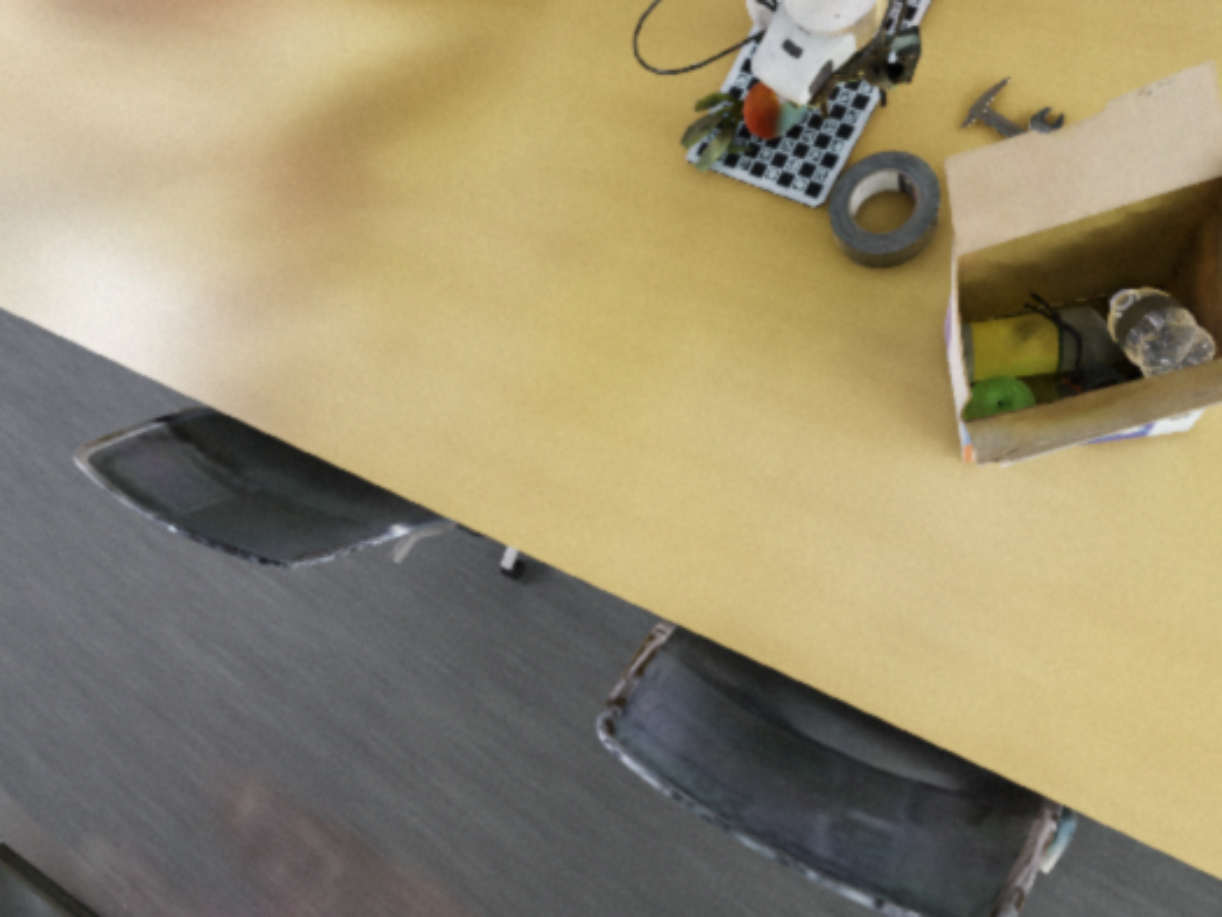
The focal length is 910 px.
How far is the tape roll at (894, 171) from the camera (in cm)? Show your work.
Actual size ≈ 13.4 cm
Edges: (883, 152), (883, 268)
Apparent size = 268 − 152 = 116 px
Depth = focal length × actual size / apparent size = 910 × 13.4 / 116 = 105.1 cm
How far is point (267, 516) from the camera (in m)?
1.35
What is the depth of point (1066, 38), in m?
1.07
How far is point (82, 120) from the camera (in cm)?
161.3
